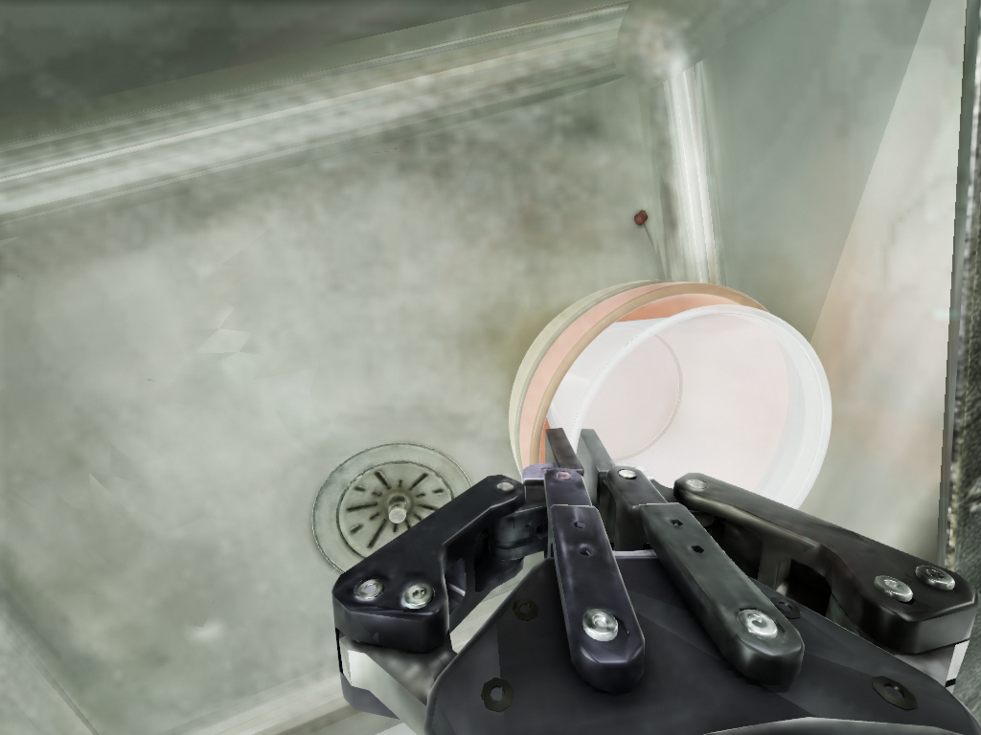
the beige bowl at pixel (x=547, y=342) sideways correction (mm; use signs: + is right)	-4
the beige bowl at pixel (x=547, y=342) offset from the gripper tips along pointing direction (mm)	42
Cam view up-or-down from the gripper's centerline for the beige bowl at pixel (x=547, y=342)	up
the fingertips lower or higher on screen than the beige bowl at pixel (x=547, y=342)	lower
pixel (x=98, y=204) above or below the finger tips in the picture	above
